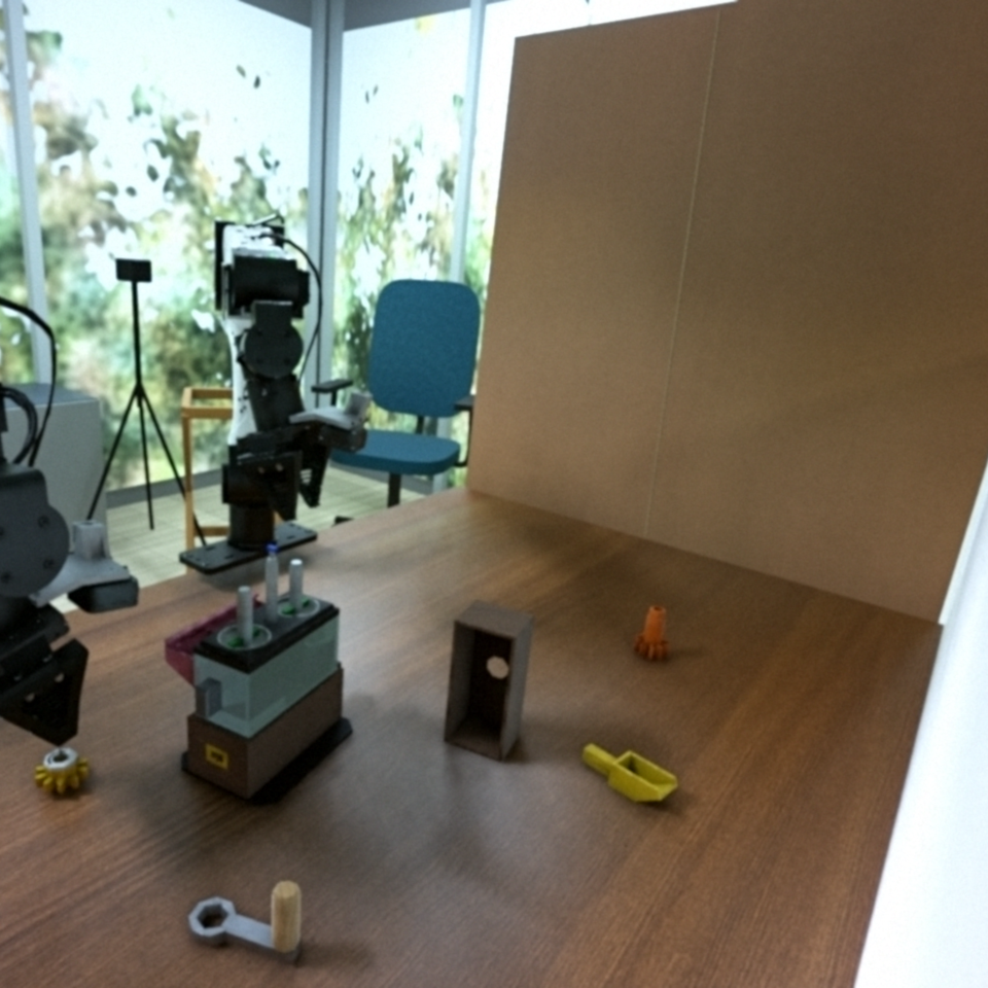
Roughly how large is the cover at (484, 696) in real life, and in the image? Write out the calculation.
Actual size ≈ 13.6 cm
Edges: (477, 754), (496, 605)
Size in the image = sqrt((496 - 477)^2 + (754 - 605)^2) = 150 px
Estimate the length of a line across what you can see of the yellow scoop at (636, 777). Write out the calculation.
Actual size ≈ 7.9 cm
Edges: (584, 748), (666, 795)
Size in the image = sqrt((666 - 584)^2 + (795 - 748)^2) = 95 px
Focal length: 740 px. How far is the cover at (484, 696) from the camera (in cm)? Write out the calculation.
Distance = focal length * actual size / size in the image = 740 * 13.6 / 150 = 67.1 cm
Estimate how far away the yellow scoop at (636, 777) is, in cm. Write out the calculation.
Distance = focal length * actual size / size in the image = 740 * 7.9 / 95 = 61.5 cm
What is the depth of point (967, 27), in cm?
88.3
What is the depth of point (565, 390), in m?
1.300
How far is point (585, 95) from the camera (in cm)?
119.4
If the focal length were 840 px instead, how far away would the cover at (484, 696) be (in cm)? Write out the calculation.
Distance = focal length * actual size / size in the image = 840 * 13.6 / 150 = 76.2 cm
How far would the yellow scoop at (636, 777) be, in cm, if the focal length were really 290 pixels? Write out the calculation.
Distance = focal length * actual size / size in the image = 290 * 7.9 / 95 = 24.1 cm
